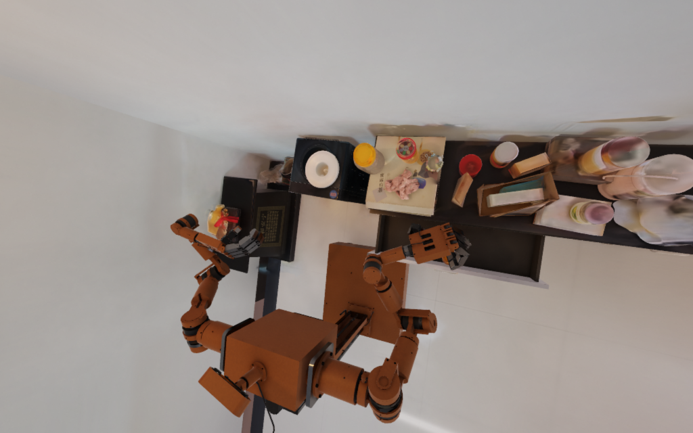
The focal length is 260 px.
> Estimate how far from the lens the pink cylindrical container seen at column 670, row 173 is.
Looks like 678 mm.
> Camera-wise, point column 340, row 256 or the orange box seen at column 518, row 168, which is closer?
It's the orange box seen at column 518, row 168.
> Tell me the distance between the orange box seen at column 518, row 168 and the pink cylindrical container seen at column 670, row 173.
Straight line: 338 mm.
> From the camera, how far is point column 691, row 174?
It's about 664 mm away.
